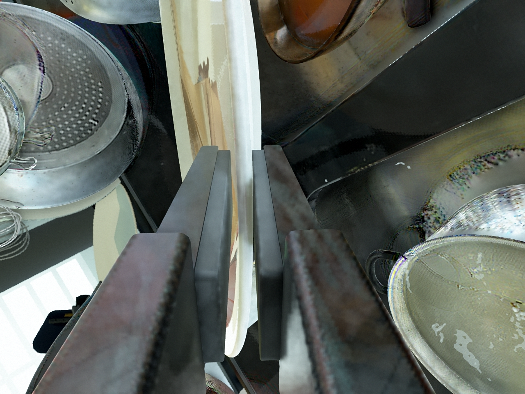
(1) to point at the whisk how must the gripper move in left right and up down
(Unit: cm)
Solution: 23.7 centimetres to the left / 14.9 centimetres down.
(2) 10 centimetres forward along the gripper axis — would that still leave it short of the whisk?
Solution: Yes.
